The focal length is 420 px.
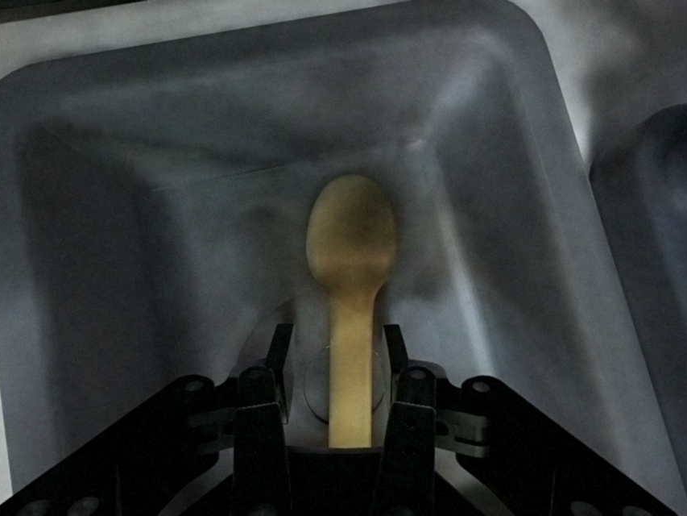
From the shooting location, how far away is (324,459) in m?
0.100

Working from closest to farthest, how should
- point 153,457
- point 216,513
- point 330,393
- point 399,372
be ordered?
point 216,513
point 153,457
point 399,372
point 330,393

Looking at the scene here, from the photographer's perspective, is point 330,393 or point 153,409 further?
point 330,393

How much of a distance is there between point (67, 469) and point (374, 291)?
0.126 meters

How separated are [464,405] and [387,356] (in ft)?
0.118

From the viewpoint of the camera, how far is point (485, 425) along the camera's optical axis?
0.122 meters

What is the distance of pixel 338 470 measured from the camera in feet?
0.319

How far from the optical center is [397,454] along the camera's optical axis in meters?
0.093

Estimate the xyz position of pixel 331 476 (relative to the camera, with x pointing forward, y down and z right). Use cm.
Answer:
(9.5, 5.0, -0.3)

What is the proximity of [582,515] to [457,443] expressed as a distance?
1.82 inches

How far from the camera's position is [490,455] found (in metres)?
0.129

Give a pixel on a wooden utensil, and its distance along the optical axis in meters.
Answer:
(355, 205), 0.197 meters

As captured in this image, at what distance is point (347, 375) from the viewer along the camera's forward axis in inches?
7.19

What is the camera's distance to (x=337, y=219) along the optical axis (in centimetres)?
19.5

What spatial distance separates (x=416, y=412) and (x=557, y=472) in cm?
3.3

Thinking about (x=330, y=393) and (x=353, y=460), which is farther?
(x=330, y=393)

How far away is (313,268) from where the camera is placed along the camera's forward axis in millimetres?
189

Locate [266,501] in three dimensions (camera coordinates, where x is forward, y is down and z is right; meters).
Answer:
(0.080, 0.047, -0.015)
